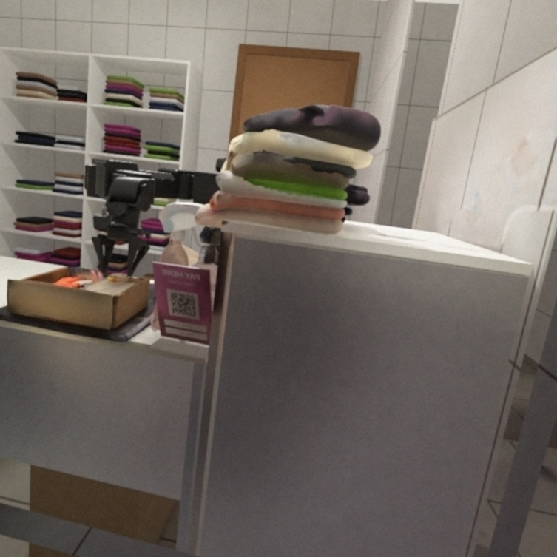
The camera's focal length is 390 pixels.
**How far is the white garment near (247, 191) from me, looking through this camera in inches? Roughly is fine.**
25 inches

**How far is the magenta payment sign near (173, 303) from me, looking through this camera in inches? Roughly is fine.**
26 inches

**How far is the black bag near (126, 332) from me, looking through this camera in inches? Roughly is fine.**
27 inches

